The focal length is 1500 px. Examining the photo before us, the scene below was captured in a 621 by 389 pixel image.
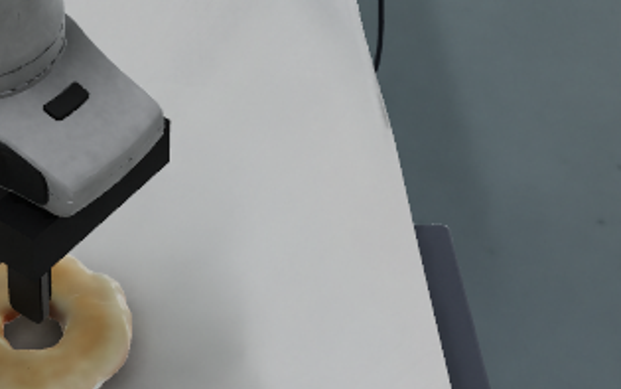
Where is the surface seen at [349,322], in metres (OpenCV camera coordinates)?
(0.021, 0.070, 0.832)

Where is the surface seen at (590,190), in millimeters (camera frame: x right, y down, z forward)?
(367, -6, 2019)

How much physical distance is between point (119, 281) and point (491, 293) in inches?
42.84

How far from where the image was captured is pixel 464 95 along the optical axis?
7.008ft

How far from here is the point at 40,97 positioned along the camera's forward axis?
59.4 centimetres

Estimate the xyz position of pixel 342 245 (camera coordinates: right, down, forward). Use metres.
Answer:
(0.018, 0.029, 0.873)

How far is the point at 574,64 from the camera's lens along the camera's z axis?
2.206 metres

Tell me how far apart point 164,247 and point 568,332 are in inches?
41.84

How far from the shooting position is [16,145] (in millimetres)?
578

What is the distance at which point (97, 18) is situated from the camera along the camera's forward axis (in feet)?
3.294

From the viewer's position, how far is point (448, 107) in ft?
6.940

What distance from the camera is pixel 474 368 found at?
124.4 centimetres

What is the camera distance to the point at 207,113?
0.945 metres

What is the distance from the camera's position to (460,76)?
2166 millimetres

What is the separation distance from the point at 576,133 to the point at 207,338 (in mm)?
1360
